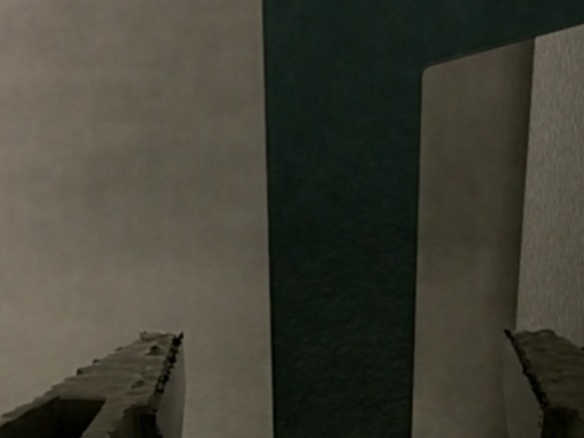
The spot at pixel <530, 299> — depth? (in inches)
7.5 inches
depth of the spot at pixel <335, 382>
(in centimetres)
12.5 centimetres
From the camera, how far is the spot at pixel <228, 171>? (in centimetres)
20.3 centimetres
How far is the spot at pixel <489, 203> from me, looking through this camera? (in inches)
8.0 inches
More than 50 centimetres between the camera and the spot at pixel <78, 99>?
no
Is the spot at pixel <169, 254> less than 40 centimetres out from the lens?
yes
